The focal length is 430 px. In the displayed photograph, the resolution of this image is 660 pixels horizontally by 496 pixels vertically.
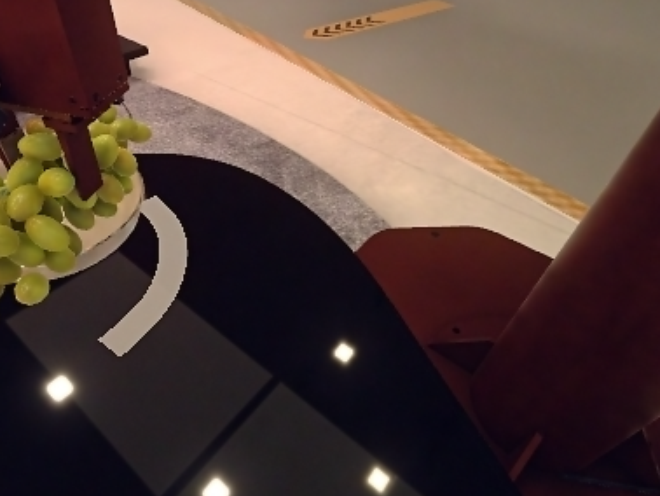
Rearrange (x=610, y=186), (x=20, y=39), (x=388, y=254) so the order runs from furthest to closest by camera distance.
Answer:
(x=388, y=254), (x=610, y=186), (x=20, y=39)

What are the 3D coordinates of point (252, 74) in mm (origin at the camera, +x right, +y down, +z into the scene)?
(-314, -685, 1641)

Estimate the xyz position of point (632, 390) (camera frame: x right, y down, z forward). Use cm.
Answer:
(21.9, 10.4, 35.4)

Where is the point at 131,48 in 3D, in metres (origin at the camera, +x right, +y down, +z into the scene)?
(-0.721, -0.725, 1.449)

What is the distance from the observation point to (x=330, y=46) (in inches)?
75.93

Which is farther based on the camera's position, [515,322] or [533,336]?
[515,322]

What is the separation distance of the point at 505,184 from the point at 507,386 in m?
0.953

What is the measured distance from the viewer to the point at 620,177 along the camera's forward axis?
318 millimetres

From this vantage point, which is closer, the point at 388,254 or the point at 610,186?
the point at 610,186

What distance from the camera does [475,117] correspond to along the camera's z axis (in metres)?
1.561

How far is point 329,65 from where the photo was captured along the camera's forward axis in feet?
5.811

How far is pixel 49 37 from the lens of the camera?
0.202 meters

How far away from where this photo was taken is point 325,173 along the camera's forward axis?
1209 millimetres

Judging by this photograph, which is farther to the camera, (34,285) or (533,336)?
(533,336)

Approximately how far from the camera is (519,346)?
0.420m

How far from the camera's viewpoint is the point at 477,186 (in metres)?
1.263

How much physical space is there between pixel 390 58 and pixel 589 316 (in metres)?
1.772

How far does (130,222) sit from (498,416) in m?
0.415

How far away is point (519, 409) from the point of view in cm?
43.4

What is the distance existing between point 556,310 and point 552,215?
928mm

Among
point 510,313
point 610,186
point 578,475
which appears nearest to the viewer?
point 610,186

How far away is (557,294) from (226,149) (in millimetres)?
1051

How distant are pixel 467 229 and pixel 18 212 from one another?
63.9cm
